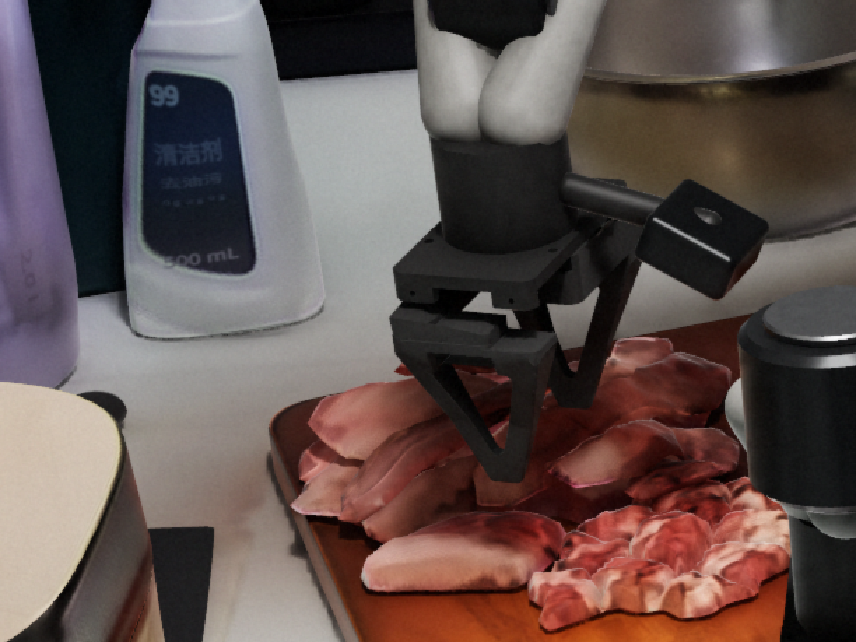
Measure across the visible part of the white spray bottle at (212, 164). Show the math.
True span ≈ 8.4 cm
Endpoints: (123, 174), (296, 155)
Span in pixels = sqrt((296 - 123)^2 + (174 - 155)^2) = 174 px
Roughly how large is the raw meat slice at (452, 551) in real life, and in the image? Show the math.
True span ≈ 7.9 cm
Endpoints: (373, 553), (559, 549)
Span in pixels = sqrt((559 - 373)^2 + (553 - 549)^2) = 186 px
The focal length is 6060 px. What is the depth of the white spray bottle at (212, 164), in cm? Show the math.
Depth = focal length * true span / span in pixels = 6060 * 8.4 / 174 = 292.6 cm
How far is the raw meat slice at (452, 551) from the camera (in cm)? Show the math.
Depth = focal length * true span / span in pixels = 6060 * 7.9 / 186 = 257.4 cm
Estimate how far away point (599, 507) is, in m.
2.633
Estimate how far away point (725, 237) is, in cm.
247.6
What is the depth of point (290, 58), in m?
3.174
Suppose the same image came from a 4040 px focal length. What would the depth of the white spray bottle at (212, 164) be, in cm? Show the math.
Depth = focal length * true span / span in pixels = 4040 * 8.4 / 174 = 195.0 cm
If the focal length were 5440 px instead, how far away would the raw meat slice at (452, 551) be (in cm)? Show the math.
Depth = focal length * true span / span in pixels = 5440 * 7.9 / 186 = 231.1 cm
